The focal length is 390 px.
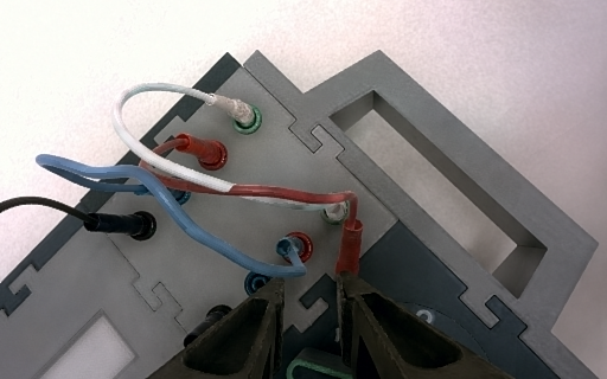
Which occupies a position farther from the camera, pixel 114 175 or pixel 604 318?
pixel 604 318

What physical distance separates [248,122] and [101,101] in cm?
17.5

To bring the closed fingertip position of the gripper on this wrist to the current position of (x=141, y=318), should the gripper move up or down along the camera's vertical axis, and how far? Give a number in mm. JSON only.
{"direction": "down", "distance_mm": 19}

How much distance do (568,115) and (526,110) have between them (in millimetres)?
24

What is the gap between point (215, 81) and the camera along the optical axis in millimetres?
178

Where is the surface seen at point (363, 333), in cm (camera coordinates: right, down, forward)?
(1.5, 3.6, 9.6)

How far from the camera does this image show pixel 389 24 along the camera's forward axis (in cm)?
25.8

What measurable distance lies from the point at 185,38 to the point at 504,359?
273 millimetres

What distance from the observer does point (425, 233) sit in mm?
157

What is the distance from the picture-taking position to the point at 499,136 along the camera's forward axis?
24.0cm

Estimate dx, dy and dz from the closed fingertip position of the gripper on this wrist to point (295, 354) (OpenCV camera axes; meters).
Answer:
(-0.005, 0.031, 0.034)

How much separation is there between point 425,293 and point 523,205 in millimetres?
52

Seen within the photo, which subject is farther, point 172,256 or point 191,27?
point 191,27

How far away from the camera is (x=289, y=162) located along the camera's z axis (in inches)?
6.64

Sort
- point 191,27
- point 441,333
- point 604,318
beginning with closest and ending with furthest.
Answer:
point 441,333 < point 604,318 < point 191,27

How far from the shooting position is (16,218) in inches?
11.25

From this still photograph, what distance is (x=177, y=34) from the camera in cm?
28.1

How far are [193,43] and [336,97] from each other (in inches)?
6.24

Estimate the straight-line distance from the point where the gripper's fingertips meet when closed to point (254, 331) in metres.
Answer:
0.028

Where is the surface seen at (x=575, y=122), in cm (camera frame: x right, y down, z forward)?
(16.5, -4.1, 23.5)

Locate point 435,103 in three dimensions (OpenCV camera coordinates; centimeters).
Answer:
(5.5, -3.6, 16.2)

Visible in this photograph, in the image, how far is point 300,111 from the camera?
0.170m

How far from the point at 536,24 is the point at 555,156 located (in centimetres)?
8.5

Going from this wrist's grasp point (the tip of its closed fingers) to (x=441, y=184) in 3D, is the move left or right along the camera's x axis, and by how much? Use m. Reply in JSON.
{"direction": "right", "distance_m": 0.085}

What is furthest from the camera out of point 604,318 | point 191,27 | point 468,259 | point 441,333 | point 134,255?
point 191,27

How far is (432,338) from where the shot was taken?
8.5 cm

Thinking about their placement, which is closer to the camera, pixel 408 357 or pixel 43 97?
pixel 408 357
